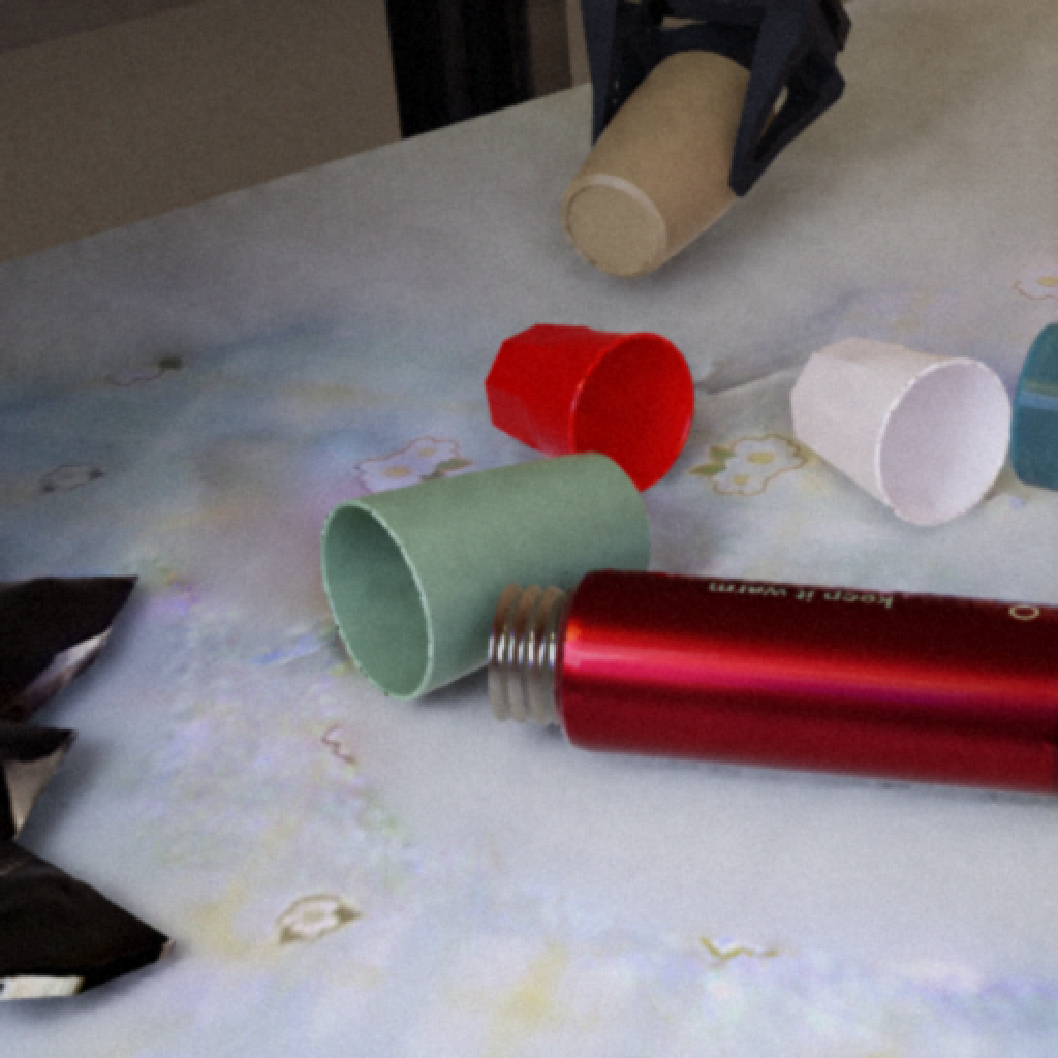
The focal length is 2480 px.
Operator: To pick up the small white cup located at (x=891, y=437), how wide is it across? Round it.
Robot: 8 cm
